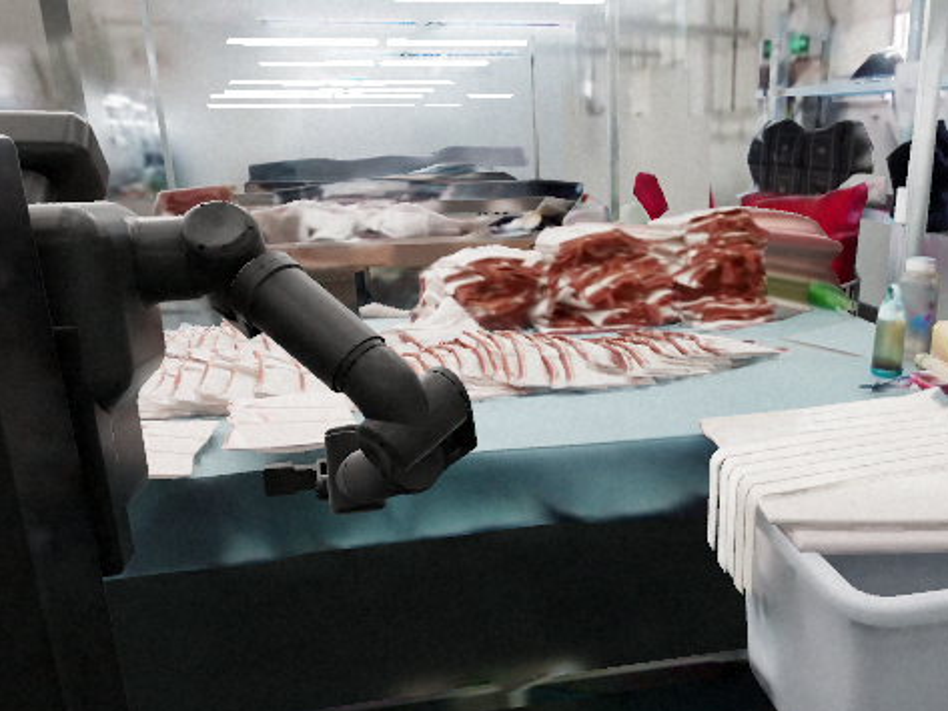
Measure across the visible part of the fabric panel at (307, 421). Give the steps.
Real span ≈ 20.4 cm
Edges: (232, 428), (352, 418)
Apparent span = sqrt((352 - 232)^2 + (428 - 418)^2) = 120 px
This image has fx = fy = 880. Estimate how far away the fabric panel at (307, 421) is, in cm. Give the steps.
Distance from the camera = focal length * real span / apparent span = 880 * 20.4 / 120 = 149.6 cm
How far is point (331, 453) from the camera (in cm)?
122.8
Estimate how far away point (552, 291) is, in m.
2.512
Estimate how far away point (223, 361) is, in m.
1.958
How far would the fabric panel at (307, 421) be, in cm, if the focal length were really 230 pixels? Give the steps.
Distance from the camera = focal length * real span / apparent span = 230 * 20.4 / 120 = 39.1 cm
